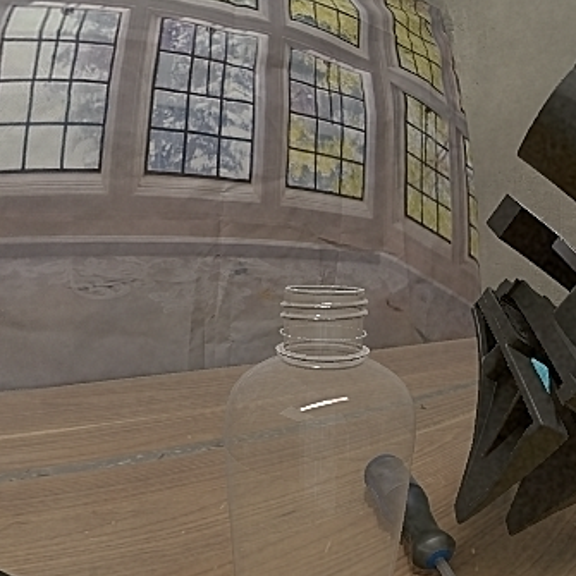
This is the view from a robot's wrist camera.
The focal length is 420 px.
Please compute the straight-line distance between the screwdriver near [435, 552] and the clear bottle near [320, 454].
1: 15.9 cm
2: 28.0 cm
1
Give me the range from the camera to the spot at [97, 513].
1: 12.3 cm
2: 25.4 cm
2
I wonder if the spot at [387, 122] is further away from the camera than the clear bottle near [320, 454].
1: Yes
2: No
1
